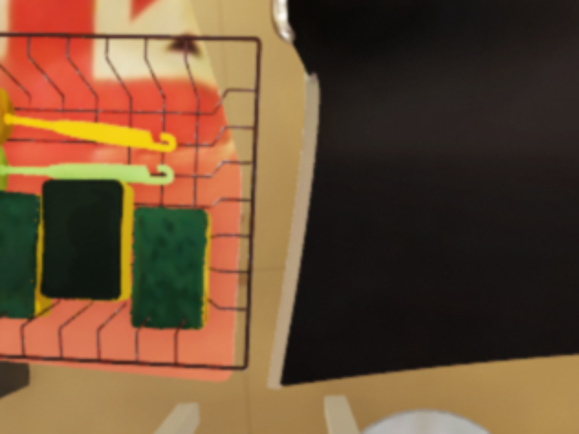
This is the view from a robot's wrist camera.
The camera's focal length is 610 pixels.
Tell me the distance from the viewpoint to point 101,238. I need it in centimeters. I'd say 52.2 cm.
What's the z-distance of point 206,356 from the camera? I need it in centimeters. It's roughly 55.4 cm from the lens.
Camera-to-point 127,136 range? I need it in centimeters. About 54.8 cm from the camera.
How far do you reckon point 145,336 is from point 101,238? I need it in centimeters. I get 10.1 cm.
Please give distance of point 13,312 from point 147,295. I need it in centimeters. Just about 12.0 cm.
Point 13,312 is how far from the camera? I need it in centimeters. About 51.4 cm.
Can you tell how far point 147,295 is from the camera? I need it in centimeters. Its depth is about 51.7 cm.
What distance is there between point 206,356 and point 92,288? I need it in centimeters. Around 12.1 cm.
